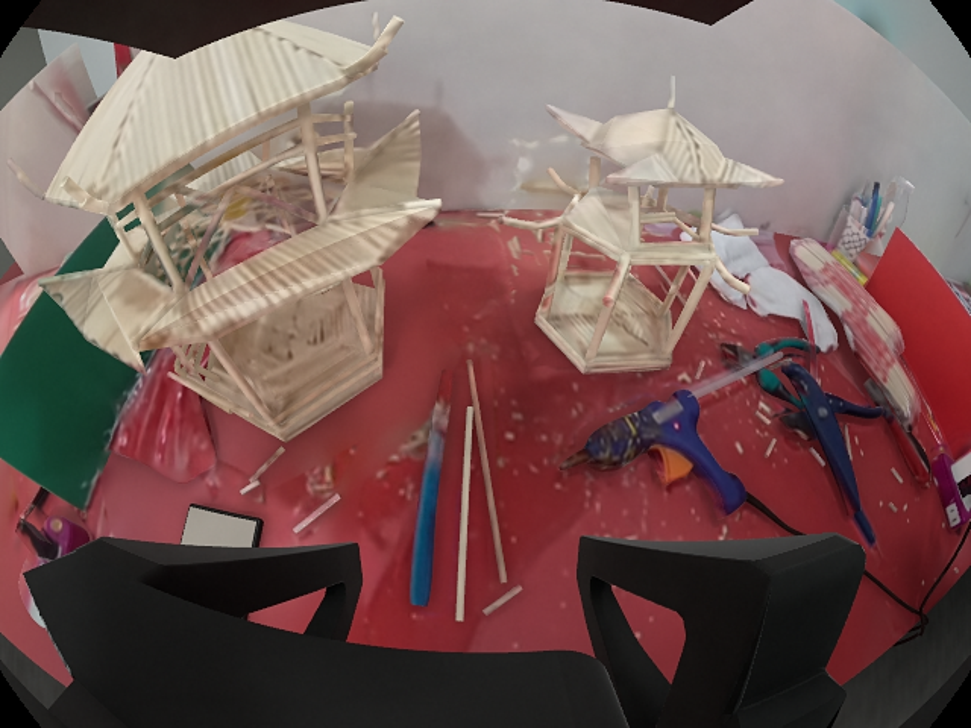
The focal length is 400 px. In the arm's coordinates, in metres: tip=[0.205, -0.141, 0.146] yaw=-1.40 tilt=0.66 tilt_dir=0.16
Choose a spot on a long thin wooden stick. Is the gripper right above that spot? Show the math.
Long thin wooden stick: at (461, 558)
Spot straight below the gripper: (474, 596)
Offset right in the image ≈ -0.008 m
Offset up in the image ≈ 0.025 m
Image right, in the arm's axes = (cos(yaw), sin(yaw)) = (cos(-1.40), sin(-1.40)) = (0.170, -0.985)
Image up, in the arm's axes = (-sin(yaw), cos(yaw)) = (0.985, 0.170)
Move = offset right · image right + offset up · image up = -0.008 · (0.170, -0.985) + 0.025 · (0.985, 0.170) = (0.023, 0.012) m
New position = tip + move = (0.205, -0.141) + (0.023, 0.012) = (0.228, -0.129) m
Length of the move = √(0.023² + 0.012²) = 0.026 m
Lined up (within 0.02 m)? 0.026 ≥ 0.02, so no
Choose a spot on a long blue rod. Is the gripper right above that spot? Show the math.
Long blue rod: at (425, 572)
Spot straight below the gripper: (474, 596)
Offset right in the image ≈ -0.031 m
Offset up in the image ≈ 0.014 m
Image right, in the arm's axes = (cos(yaw), sin(yaw)) = (cos(-1.40), sin(-1.40)) = (0.170, -0.985)
Image up, in the arm's axes = (-sin(yaw), cos(yaw)) = (0.985, 0.170)
Move = offset right · image right + offset up · image up = -0.031 · (0.170, -0.985) + 0.014 · (0.985, 0.170) = (0.009, 0.033) m
New position = tip + move = (0.205, -0.141) + (0.009, 0.033) = (0.214, -0.108) m
Length of the move = √(0.009² + 0.033²) = 0.034 m
Lined up (within 0.02 m)? 0.034 ≥ 0.02, so no
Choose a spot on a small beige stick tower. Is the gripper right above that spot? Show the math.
Small beige stick tower: at (580, 314)
Spot straight below the gripper: (474, 596)
Offset right in the image ≈ 0.098 m
Offset up in the image ≈ 0.245 m
Image right, in the arm's axes = (cos(yaw), sin(yaw)) = (cos(-1.40), sin(-1.40)) = (0.170, -0.985)
Image up, in the arm's axes = (-sin(yaw), cos(yaw)) = (0.985, 0.170)
Move = offset right · image right + offset up · image up = 0.098 · (0.170, -0.985) + 0.245 · (0.985, 0.170) = (0.258, -0.055) m
New position = tip + move = (0.205, -0.141) + (0.258, -0.055) = (0.463, -0.196) m
Length of the move = √(0.258² + (-0.055)²) = 0.264 m
Lined up (within 0.02 m)? 0.264 ≥ 0.02, so no
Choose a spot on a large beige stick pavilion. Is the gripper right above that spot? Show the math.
Large beige stick pavilion: at (285, 358)
Spot straight below the gripper: (474, 596)
Offset right in the image ≈ -0.175 m
Offset up in the image ≈ 0.186 m
Image right, in the arm's axes = (cos(yaw), sin(yaw)) = (cos(-1.40), sin(-1.40)) = (0.170, -0.985)
Image up, in the arm's axes = (-sin(yaw), cos(yaw)) = (0.985, 0.170)
Move = offset right · image right + offset up · image up = -0.175 · (0.170, -0.985) + 0.186 · (0.985, 0.170) = (0.153, 0.204) m
New position = tip + move = (0.205, -0.141) + (0.153, 0.204) = (0.358, 0.063) m
Length of the move = √(0.153² + 0.204²) = 0.255 m
Lined up (within 0.02 m)? 0.255 ≥ 0.02, so no
